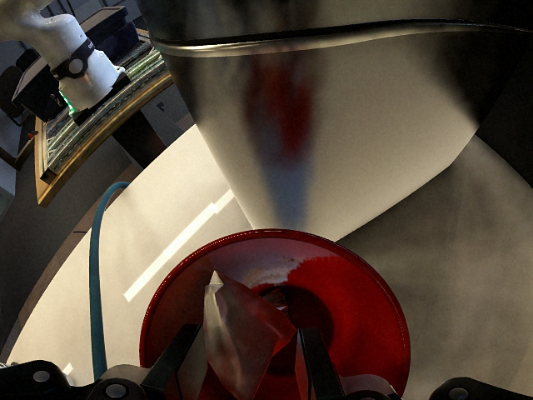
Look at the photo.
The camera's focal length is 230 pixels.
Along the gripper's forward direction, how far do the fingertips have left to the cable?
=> Approximately 2 cm.
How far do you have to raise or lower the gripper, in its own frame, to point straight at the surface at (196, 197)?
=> It's 7 cm up in the gripper's frame.
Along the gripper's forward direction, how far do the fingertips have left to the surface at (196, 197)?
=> Approximately 14 cm.
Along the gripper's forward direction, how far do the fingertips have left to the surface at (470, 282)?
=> Approximately 7 cm.
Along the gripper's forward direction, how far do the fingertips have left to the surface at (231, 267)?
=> Approximately 2 cm.
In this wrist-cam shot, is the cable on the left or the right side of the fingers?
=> Pretty sure it's left.
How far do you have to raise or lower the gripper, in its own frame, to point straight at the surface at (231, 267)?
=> It's 3 cm up.
